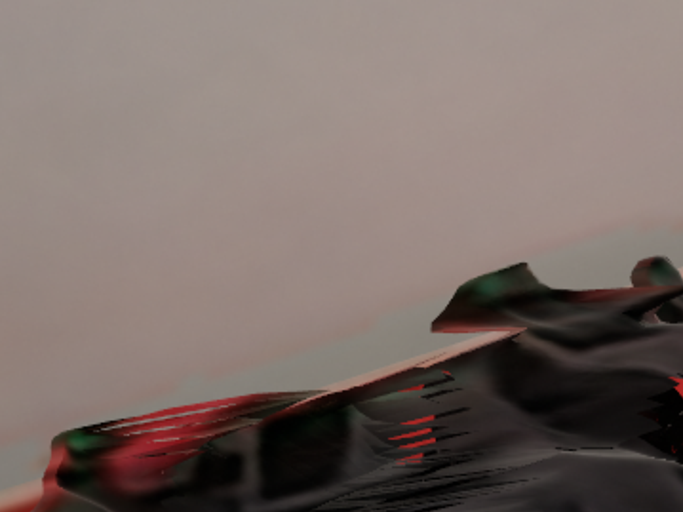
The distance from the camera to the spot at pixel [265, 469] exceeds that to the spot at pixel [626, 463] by 5.4cm.
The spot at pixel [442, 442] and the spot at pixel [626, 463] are 4.4cm apart.
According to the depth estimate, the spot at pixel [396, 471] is 29.9cm from the camera.
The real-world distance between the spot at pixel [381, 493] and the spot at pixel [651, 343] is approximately 3.7cm.
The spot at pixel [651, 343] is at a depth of 28.5cm.
